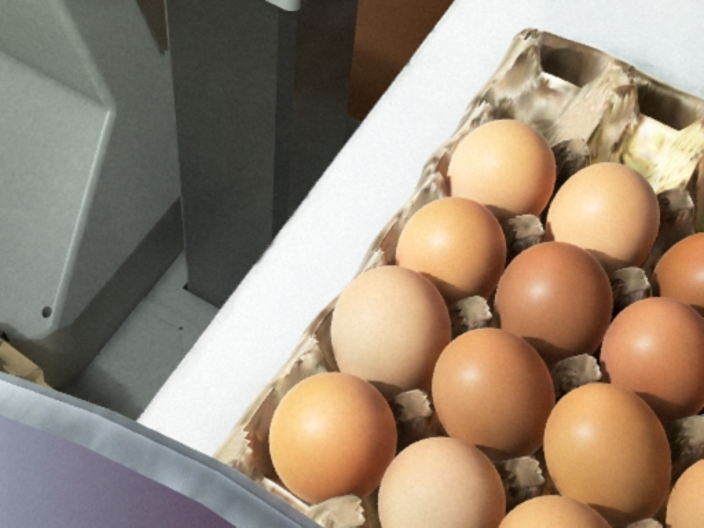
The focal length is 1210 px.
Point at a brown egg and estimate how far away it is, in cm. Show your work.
Pixel: (333, 446)
Edge pixels: (269, 446), (395, 427)
Apparent size = sqrt((395 - 269)^2 + (446 - 427)^2) = 127 px
Physical size: about 4.5 cm
Distance from the camera = focal length * physical size / apparent size = 1210 * 4.5 / 127 = 42.9 cm
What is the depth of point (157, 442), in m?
0.152
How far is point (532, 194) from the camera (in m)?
0.486
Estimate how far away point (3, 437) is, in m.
0.156
